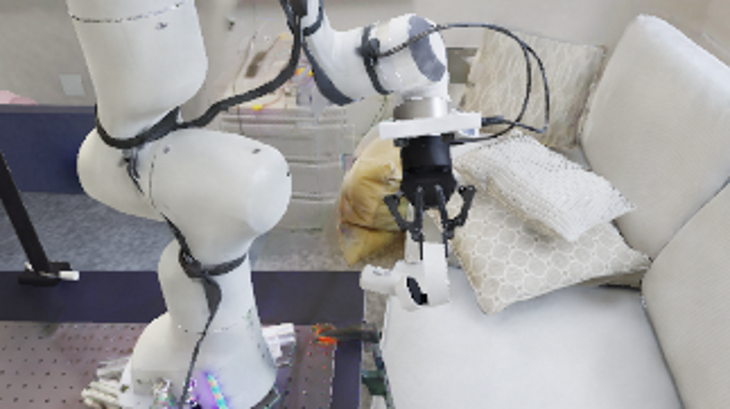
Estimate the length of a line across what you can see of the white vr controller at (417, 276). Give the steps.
True size ≈ 12.5 cm
Edge pixels: (362, 288), (447, 271)
Apparent size = √((447 - 362)² + (288 - 271)²) = 87 px
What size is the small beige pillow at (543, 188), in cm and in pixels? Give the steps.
True size ≈ 36.7 cm
Edge pixels: (472, 149), (604, 223)
Apparent size = √((604 - 472)² + (223 - 149)²) = 151 px
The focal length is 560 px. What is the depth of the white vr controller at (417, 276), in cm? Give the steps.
Distance from the camera = focal length · true size / apparent size = 560 · 12.5 / 87 = 80.5 cm
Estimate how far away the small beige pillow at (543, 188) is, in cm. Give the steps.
Distance from the camera = focal length · true size / apparent size = 560 · 36.7 / 151 = 136.1 cm
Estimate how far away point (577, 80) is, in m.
2.001
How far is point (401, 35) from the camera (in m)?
0.734
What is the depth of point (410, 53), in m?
0.732
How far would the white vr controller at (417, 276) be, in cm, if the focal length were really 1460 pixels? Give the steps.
Distance from the camera = focal length · true size / apparent size = 1460 · 12.5 / 87 = 209.8 cm
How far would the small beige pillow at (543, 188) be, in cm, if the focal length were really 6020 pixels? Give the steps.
Distance from the camera = focal length · true size / apparent size = 6020 · 36.7 / 151 = 1463.1 cm
